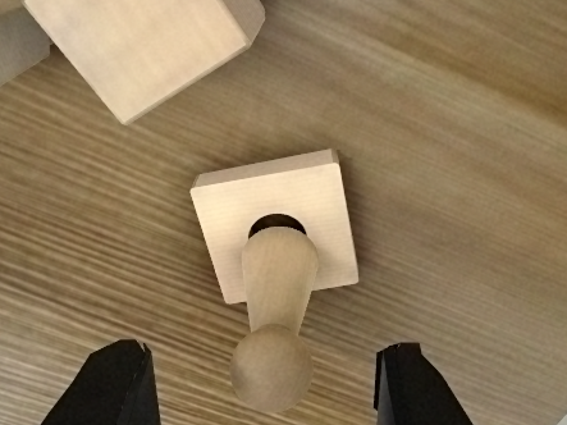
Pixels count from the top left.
How far into the scene is the square block seen at (222, 225), counting from the camera? Answer in cm. No need to be exact. Reply in plain English.

The estimated depth of the square block seen at (222, 225) from the camera is 19 cm.

So how far away from us is pixel (234, 337) in this picture? Answer in cm. No need to be exact. Reply in plain English.

Pixel (234, 337) sits 22 cm from the camera.

How far back from the lens is pixel (453, 400)? Answer in cm. No need to be exact. Reply in plain English.

The camera sees pixel (453, 400) at a depth of 12 cm.

